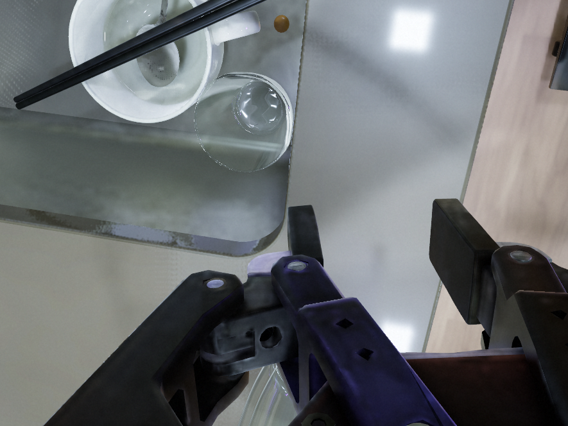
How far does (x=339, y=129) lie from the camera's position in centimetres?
28.2

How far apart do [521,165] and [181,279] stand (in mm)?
1046

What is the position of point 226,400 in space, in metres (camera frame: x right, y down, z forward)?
(-0.013, 0.041, 0.117)

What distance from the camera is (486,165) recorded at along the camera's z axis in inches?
47.35

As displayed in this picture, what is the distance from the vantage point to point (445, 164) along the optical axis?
281mm

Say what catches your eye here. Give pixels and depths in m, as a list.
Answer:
- black utensil (168, 37): 0.374 m
- small glass (230, 120): 0.453 m

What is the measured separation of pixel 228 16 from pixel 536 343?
0.326 m

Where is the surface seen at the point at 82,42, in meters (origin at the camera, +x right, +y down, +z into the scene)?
(-0.154, -0.131, 0.406)

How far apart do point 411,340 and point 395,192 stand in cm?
9.8

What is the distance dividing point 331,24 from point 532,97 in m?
1.010

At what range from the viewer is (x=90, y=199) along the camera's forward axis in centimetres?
38.9

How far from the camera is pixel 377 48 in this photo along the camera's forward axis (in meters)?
0.262

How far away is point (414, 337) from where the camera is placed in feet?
1.078

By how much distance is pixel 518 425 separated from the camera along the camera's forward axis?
8.1cm

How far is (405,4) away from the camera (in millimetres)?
252

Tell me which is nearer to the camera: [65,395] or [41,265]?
[41,265]

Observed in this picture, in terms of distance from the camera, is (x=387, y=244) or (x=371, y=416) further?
(x=387, y=244)

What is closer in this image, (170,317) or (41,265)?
(170,317)
